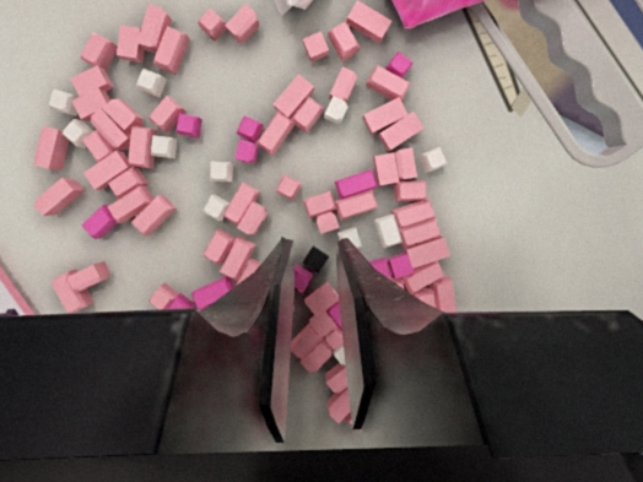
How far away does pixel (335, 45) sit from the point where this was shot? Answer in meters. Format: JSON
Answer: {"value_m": 0.151}
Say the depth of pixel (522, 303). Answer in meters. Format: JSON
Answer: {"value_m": 0.170}
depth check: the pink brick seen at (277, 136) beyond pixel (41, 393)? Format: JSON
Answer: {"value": true}
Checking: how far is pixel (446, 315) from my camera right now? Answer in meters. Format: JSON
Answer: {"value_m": 0.038}
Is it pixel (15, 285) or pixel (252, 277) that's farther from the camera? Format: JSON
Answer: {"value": "pixel (15, 285)"}
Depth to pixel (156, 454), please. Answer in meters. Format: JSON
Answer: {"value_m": 0.031}
